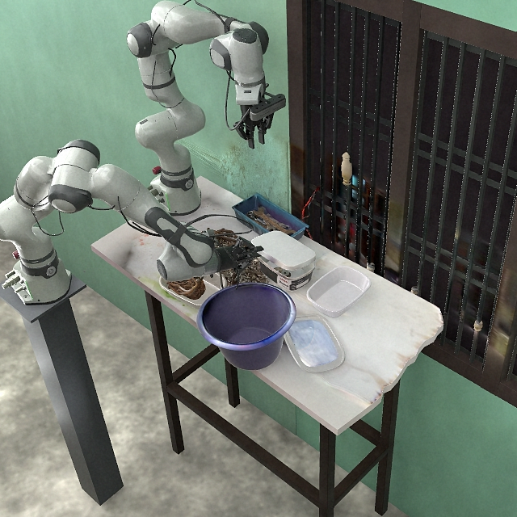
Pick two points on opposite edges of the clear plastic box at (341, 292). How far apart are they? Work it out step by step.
Real size ≈ 14.4 cm
Edge pixels: (324, 275), (354, 305)
Size in the image = √((354 − 324)² + (305 − 275)²) = 42 px
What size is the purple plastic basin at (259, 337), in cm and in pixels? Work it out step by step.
Real size ≈ 27.3 cm
Edge pixels: (203, 302), (283, 339)
Size in the image = √((283 − 203)² + (339 − 302)²) = 88 px
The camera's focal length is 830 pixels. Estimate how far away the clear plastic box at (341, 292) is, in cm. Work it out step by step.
Distance = focal length × real size ÷ size in the image = 830 × 14.4 ÷ 42 = 284.6 cm
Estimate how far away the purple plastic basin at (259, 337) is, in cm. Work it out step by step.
Distance = focal length × real size ÷ size in the image = 830 × 27.3 ÷ 88 = 257.5 cm
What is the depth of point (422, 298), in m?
2.810
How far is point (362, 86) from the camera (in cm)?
246.7
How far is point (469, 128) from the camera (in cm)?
231.5
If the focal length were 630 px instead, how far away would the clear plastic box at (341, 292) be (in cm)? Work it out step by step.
Distance = focal length × real size ÷ size in the image = 630 × 14.4 ÷ 42 = 216.0 cm
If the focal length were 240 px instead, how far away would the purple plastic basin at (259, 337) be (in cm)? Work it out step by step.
Distance = focal length × real size ÷ size in the image = 240 × 27.3 ÷ 88 = 74.5 cm
